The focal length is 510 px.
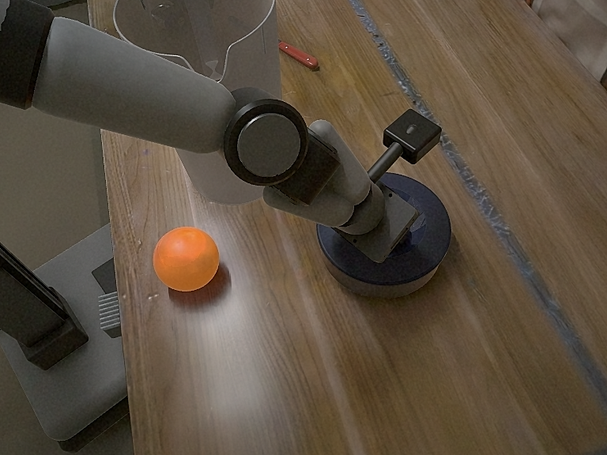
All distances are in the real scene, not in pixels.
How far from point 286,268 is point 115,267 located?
217 millimetres

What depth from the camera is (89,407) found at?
1236 mm

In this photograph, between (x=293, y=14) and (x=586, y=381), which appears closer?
(x=586, y=381)

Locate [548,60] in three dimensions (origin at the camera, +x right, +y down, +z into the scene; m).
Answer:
(0.383, -0.261, 0.805)

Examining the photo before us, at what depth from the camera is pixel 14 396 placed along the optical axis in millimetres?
1455

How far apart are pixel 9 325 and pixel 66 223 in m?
0.696

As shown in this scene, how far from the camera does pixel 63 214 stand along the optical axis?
1792 millimetres

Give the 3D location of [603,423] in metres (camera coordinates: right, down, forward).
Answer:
(0.301, 0.197, 0.517)

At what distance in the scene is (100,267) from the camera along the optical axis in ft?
4.671

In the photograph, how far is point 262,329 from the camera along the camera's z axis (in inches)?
23.40

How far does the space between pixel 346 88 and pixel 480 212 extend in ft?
0.947

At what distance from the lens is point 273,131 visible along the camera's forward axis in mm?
360

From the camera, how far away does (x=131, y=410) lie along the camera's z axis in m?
0.554

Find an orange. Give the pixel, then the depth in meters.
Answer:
[189, 266], 0.573 meters

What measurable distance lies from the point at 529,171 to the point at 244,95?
1.545ft

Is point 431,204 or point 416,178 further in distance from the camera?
point 416,178

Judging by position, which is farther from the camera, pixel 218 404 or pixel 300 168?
pixel 218 404

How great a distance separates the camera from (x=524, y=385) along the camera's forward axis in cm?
54.2
